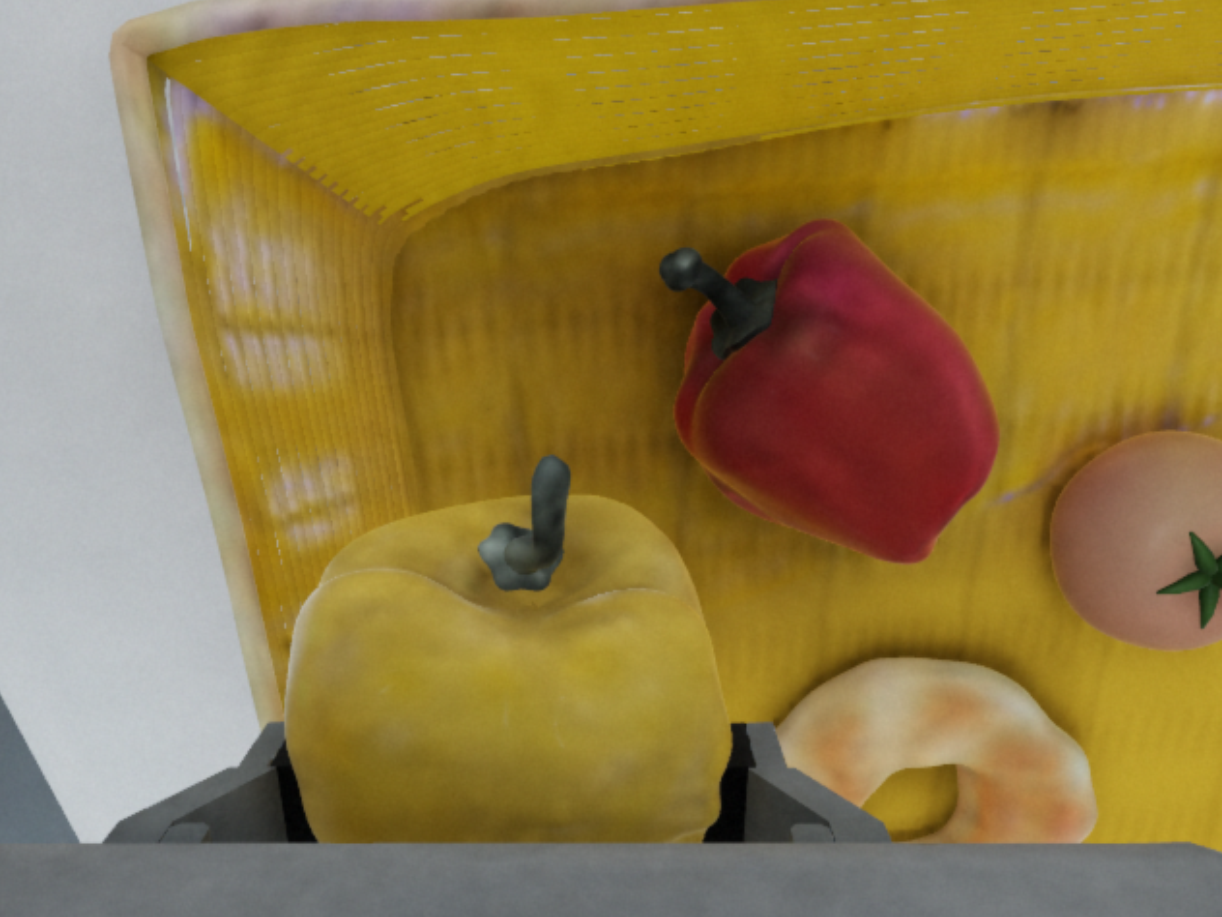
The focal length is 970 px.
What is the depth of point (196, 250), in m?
0.209
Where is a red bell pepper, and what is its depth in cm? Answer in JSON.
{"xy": [888, 385], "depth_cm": 20.7}
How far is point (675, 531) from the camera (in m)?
0.285
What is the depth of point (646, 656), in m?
0.131
